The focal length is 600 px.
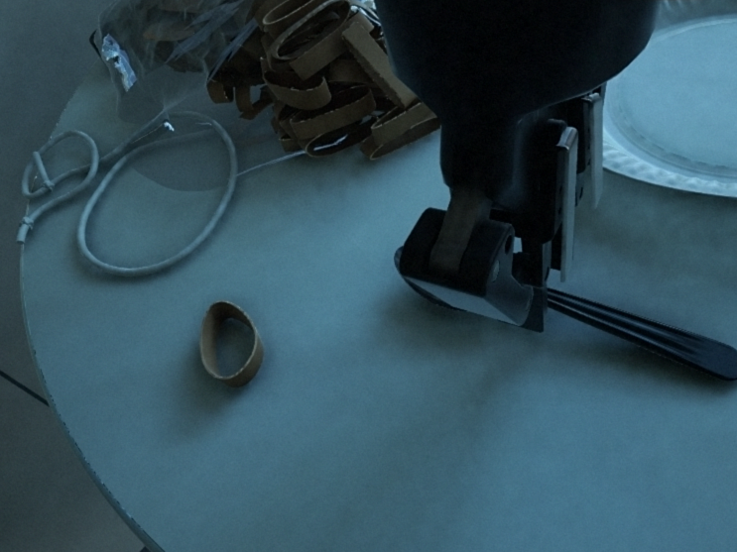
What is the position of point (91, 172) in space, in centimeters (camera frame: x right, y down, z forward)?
(-19.7, -7.4, 42.9)

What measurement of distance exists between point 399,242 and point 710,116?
0.595 feet

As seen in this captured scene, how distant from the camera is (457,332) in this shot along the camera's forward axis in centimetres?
27.8

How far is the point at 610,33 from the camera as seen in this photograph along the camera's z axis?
134mm

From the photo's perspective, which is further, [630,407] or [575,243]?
[575,243]

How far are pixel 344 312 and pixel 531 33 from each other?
0.639 ft

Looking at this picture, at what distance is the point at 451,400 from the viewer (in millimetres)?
259

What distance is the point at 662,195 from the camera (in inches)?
11.59

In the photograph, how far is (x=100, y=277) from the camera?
37.0 cm

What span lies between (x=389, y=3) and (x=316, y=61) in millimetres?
220

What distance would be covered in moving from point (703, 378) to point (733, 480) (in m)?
0.040

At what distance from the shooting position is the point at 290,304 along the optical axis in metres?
0.316

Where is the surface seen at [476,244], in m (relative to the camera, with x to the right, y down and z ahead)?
(0.030, -0.009, 0.162)

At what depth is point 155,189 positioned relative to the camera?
0.412 m

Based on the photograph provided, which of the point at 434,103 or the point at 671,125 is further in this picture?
the point at 671,125

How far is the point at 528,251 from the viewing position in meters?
0.269

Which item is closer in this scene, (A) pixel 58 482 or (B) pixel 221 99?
(B) pixel 221 99
